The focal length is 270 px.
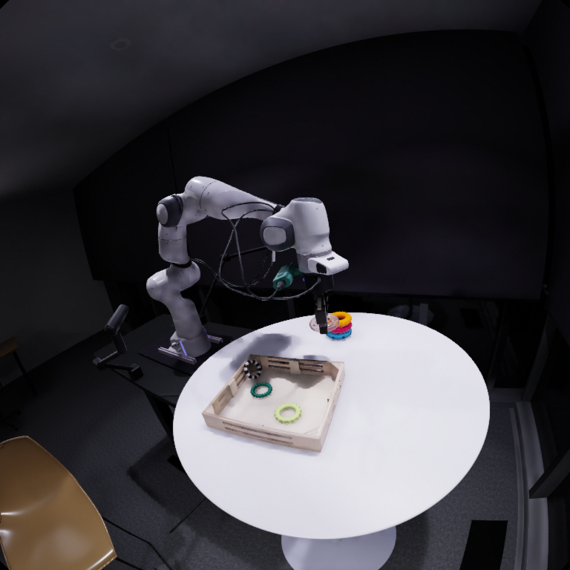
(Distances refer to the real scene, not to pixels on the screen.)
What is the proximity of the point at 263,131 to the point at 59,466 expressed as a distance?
224.4cm

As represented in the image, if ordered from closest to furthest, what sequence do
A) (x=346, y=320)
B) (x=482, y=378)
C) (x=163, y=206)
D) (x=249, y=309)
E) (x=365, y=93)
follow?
(x=482, y=378)
(x=163, y=206)
(x=346, y=320)
(x=365, y=93)
(x=249, y=309)

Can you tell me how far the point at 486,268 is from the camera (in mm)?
1348

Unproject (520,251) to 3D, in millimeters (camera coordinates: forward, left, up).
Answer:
(1198, -1408, 202)

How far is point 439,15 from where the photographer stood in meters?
0.782

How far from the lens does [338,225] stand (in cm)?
174.0

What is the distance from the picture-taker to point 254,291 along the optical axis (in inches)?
100.91

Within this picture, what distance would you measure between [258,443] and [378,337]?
55.3cm

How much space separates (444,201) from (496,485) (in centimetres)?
180.5

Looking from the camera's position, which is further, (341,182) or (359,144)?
(341,182)

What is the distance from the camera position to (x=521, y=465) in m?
1.023

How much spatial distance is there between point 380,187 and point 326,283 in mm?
1146

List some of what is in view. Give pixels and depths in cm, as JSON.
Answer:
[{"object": "wooden box", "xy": [240, 419], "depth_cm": 62.8}]

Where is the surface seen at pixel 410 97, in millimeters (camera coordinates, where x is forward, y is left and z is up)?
(1215, -729, 1093)

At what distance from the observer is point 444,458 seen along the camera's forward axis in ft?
1.343

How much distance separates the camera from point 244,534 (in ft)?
3.623

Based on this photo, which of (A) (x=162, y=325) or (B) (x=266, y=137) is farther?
(B) (x=266, y=137)

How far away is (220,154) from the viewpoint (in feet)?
6.483
